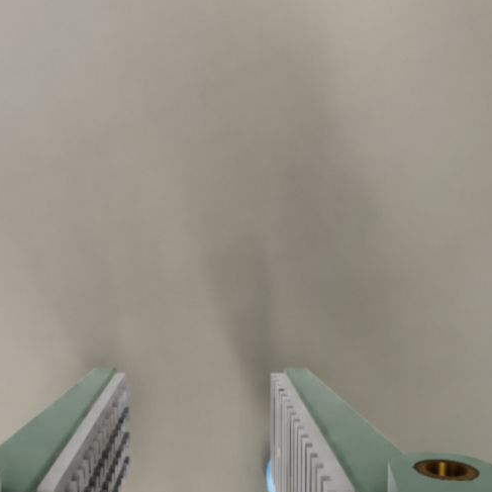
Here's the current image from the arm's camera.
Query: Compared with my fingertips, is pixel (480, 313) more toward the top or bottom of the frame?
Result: Pixel (480, 313) is closer to the top edge than the fingertips.
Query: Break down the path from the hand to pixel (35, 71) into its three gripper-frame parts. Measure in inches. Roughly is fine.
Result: 2 inches to the left / 3 inches up / 1 inch forward.
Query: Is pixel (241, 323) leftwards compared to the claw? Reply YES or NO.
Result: NO.
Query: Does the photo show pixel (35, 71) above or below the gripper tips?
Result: Pixel (35, 71) appears above the gripper tips in the photo.
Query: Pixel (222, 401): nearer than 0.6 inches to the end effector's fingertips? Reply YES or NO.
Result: NO.
